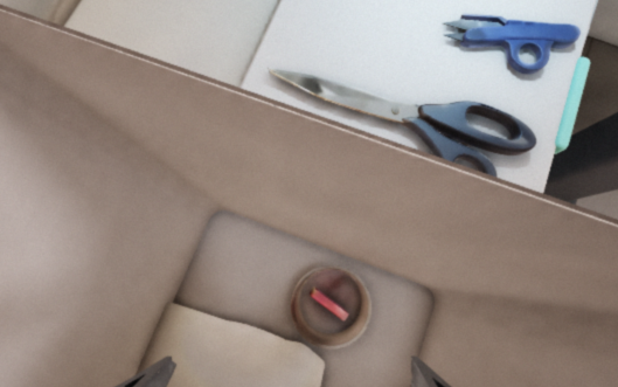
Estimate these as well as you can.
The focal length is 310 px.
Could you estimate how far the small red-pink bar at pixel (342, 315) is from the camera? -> 9.8 inches
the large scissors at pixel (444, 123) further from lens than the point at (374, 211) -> yes
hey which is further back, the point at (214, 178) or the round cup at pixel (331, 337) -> the round cup at pixel (331, 337)
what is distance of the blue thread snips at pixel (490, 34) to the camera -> 11.2 inches
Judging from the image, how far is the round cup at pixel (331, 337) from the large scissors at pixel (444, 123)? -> 8.1 inches
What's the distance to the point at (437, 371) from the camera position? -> 8.7 inches
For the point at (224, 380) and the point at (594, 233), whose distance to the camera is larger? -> the point at (224, 380)
